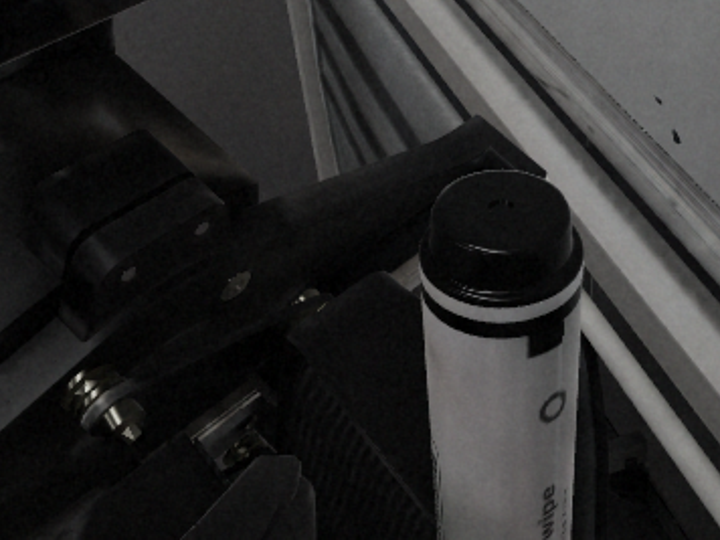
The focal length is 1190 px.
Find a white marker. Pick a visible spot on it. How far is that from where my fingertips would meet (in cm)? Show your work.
Where the fingertips would meet: pixel (535, 522), depth ≈ 12.3 cm
White marker: pixel (510, 375), depth ≈ 10.9 cm
Forward = object depth − fingertip depth = 10.9 − 12.3 = -1.4 cm
Right of the fingertips ≈ -0.3 cm
Down from the fingertips ≈ -1.8 cm
Straight-line distance = √(forward² + right² + down²) = √((-1.4)² + (-0.3)² + (-1.8)²) = 2.3 cm
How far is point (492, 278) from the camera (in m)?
0.104
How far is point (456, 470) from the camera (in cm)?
11.9
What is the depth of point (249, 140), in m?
0.976
